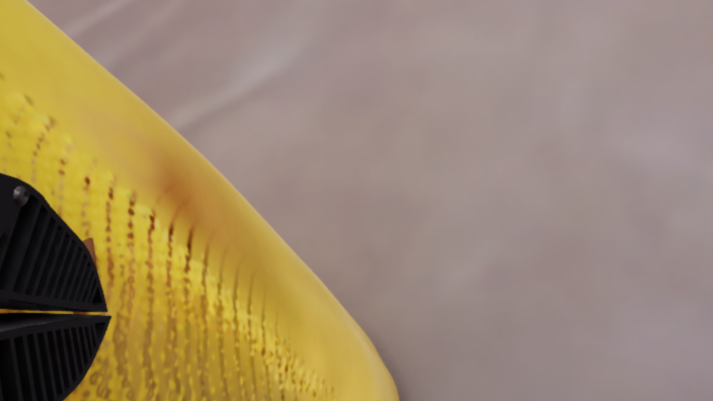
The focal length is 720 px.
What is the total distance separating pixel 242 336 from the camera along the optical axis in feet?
0.924

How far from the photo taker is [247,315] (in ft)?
0.942

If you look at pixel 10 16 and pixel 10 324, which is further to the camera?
pixel 10 16

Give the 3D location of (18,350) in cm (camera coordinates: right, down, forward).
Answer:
(-6.6, 2.9, 14.1)

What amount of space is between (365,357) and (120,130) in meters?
0.212

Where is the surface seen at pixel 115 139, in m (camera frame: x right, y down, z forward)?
(-0.079, -0.020, 0.237)

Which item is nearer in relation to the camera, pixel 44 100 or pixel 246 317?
pixel 44 100

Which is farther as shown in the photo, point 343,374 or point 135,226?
point 343,374

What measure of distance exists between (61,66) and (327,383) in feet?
0.636

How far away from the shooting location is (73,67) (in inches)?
9.13

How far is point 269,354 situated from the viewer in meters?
0.299

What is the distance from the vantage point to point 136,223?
232 mm

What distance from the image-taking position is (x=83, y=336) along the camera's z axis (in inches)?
6.45

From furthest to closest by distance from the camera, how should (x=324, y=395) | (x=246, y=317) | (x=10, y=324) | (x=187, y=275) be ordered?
(x=324, y=395)
(x=246, y=317)
(x=187, y=275)
(x=10, y=324)

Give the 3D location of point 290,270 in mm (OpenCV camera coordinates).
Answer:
(-33, 34, 350)

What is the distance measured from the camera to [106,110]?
239 mm

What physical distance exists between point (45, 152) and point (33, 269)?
0.062 m

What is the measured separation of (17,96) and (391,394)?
0.318 meters

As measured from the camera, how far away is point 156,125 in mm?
274

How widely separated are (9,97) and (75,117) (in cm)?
2.7

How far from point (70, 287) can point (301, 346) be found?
0.578 ft

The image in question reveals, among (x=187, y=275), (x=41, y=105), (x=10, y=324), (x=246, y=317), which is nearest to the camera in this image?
(x=10, y=324)

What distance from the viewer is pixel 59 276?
0.510 ft
